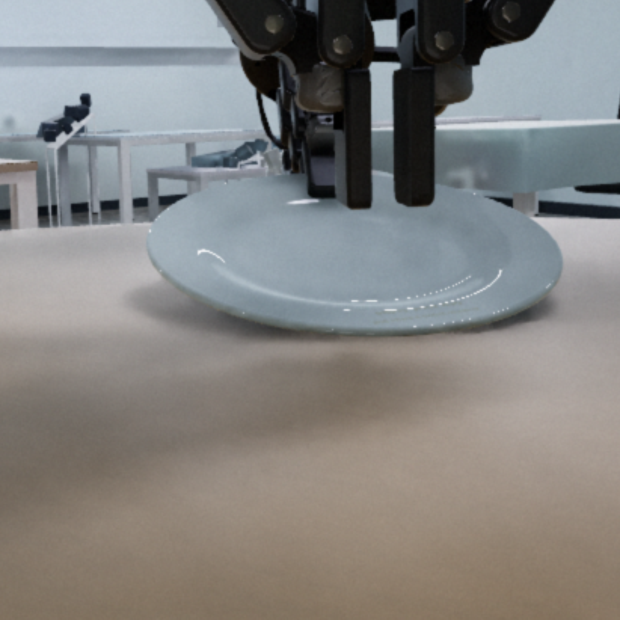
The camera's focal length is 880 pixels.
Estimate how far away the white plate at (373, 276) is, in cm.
31.9
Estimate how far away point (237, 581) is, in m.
0.132
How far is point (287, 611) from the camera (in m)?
0.123
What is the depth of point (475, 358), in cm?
24.7
